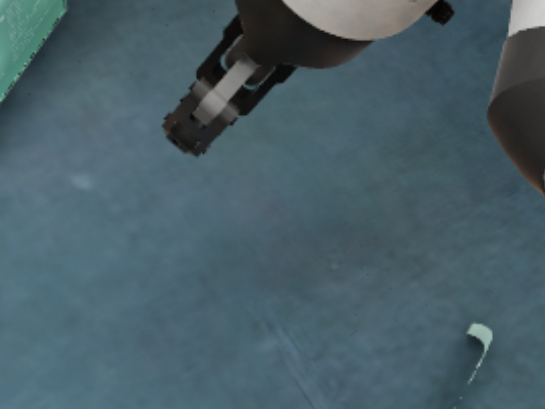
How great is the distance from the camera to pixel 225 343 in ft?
2.96

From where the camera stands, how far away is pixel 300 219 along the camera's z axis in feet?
3.12

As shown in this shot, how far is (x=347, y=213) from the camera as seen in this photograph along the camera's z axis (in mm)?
958

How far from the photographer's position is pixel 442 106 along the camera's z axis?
1.01 metres

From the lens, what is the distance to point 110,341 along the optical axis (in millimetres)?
893

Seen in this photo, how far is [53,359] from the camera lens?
2.896 feet

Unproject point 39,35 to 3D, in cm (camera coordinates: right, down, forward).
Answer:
(-15.9, -11.6, 99.2)

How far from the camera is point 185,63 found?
1006mm

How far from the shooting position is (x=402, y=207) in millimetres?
964

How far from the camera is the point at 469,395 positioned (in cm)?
90.0

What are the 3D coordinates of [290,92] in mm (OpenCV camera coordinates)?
(12, -77, 1003)

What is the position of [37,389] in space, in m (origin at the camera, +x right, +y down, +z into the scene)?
(-0.141, 0.112, 0.871)

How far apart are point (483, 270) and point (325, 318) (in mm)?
110
